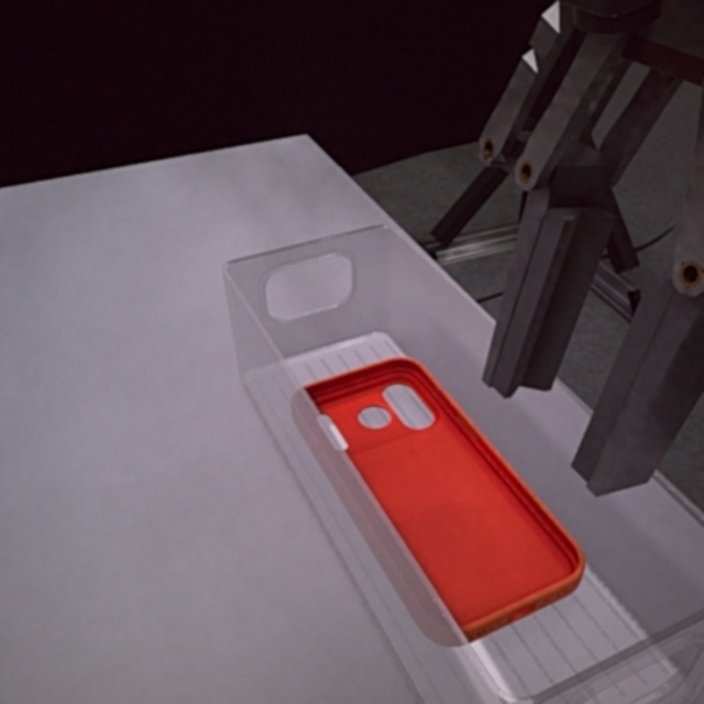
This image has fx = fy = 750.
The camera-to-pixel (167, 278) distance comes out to 507mm.
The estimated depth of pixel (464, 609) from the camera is 297mm.
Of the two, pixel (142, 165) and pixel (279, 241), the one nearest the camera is pixel (279, 241).
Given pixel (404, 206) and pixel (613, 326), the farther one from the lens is pixel (404, 206).
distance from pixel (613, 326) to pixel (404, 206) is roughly 681mm
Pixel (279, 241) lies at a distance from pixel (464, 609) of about 322mm.
